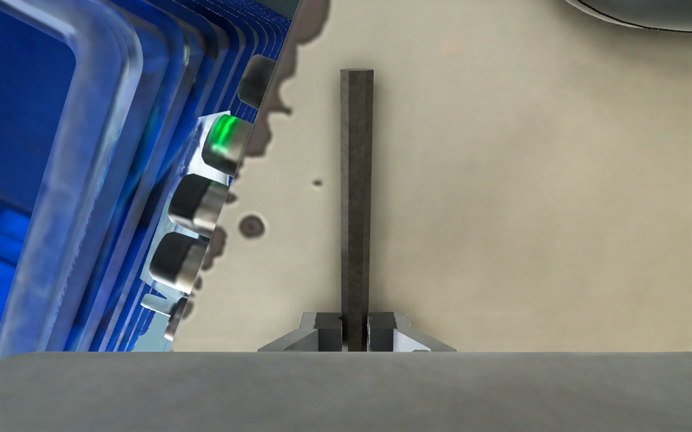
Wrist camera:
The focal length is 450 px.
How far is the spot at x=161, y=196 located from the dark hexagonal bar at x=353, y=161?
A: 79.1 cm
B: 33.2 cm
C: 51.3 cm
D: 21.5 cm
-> D
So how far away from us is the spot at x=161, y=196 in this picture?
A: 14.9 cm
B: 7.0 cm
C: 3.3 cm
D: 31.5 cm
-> D
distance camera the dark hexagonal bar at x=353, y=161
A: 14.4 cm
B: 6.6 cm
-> A
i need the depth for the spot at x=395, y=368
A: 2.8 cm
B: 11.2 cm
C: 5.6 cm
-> B
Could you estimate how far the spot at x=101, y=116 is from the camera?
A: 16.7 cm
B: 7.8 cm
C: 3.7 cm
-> A
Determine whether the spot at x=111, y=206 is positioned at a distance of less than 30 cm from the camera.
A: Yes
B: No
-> A
